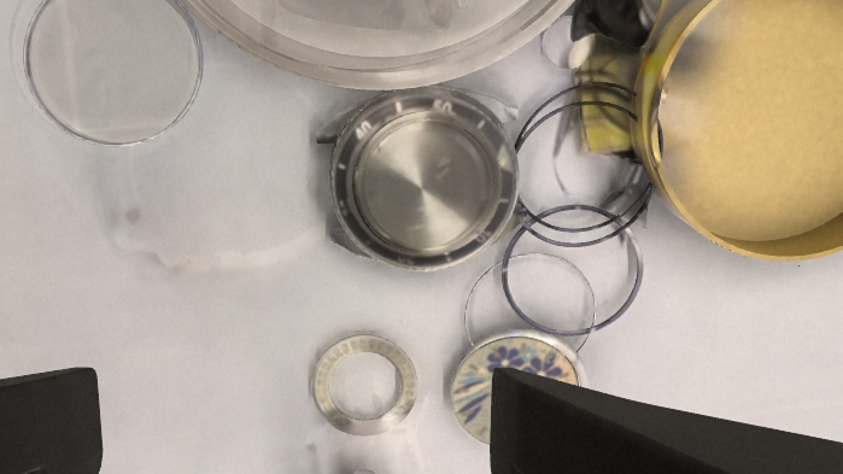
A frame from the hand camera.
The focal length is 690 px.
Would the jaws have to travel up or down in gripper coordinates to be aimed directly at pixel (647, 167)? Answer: up
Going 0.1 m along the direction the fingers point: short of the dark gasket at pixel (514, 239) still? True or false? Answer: false
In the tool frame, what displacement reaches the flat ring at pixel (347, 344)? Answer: right: 0.004 m, down: 0.016 m, forward: 0.056 m
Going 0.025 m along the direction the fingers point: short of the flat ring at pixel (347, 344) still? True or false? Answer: true
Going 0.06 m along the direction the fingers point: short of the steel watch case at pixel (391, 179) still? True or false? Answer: false
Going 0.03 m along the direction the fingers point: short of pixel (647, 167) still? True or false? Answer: true
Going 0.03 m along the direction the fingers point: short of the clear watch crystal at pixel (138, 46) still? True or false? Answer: true
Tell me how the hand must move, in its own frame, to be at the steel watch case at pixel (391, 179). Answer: right: 0.014 m, up: 0.023 m, forward: 0.047 m
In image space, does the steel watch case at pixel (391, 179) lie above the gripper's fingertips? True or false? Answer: true
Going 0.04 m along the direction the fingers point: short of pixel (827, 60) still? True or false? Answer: true
